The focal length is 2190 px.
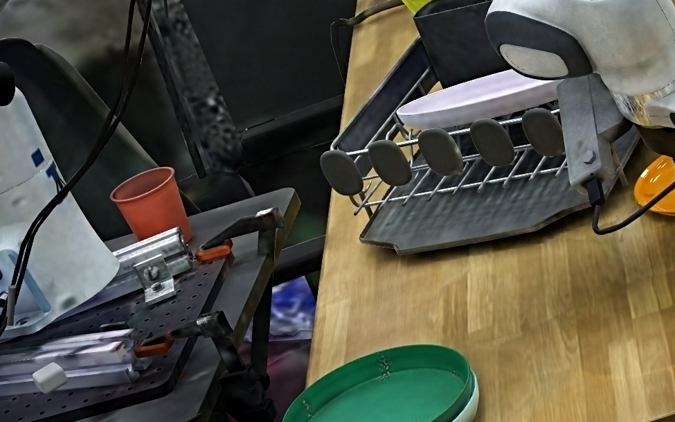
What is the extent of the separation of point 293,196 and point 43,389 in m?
0.490

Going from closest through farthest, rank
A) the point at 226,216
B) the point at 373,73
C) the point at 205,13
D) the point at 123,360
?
the point at 123,360 → the point at 226,216 → the point at 373,73 → the point at 205,13

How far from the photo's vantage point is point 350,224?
252.7 centimetres

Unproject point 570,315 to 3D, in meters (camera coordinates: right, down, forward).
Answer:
(0.223, 0.100, 2.102)

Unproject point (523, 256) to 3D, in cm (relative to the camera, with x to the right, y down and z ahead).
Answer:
(19.2, 4.6, 226.5)

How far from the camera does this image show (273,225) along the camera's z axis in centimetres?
238.6

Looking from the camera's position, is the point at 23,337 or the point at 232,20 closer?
the point at 23,337

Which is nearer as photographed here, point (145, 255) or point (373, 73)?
point (145, 255)

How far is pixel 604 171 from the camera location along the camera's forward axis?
201.0 cm

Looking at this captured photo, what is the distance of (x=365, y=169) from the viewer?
2.476 metres

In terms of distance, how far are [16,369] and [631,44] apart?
746mm

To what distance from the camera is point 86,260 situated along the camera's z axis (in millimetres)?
2275

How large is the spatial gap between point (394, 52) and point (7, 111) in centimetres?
92.0

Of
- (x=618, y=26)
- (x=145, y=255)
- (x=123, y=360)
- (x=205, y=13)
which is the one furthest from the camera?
(x=205, y=13)

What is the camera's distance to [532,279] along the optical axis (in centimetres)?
220.6

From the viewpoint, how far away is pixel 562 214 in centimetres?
227.3

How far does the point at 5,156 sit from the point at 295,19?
1293 millimetres

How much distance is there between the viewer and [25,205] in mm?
2236

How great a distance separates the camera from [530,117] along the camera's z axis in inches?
87.54

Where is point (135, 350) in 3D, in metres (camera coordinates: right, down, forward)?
(-0.202, 0.139, 2.195)

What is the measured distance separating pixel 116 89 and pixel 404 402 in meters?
0.392

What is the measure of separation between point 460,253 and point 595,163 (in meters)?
0.348

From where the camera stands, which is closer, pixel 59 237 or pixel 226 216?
pixel 59 237
